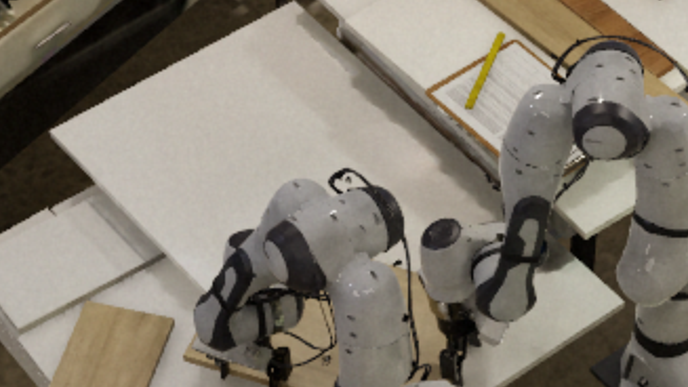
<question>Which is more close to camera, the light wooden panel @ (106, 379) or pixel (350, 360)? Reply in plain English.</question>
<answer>Pixel (350, 360) is closer to the camera.</answer>
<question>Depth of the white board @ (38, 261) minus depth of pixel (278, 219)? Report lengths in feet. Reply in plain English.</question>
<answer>The gap is 2.7 ft.</answer>
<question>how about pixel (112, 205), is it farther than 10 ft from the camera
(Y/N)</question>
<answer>Y</answer>
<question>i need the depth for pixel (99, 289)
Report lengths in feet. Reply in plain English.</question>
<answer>Its depth is about 14.0 ft.</answer>
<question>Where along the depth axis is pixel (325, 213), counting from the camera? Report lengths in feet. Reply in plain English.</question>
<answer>11.2 ft or so.</answer>
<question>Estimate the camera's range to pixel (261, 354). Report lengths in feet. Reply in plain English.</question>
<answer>Looks like 12.6 ft.</answer>
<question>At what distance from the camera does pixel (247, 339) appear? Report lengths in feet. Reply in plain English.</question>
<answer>Estimated at 12.3 ft.</answer>
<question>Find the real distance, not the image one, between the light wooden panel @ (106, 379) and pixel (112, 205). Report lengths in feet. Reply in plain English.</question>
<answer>The distance is about 1.4 ft.</answer>
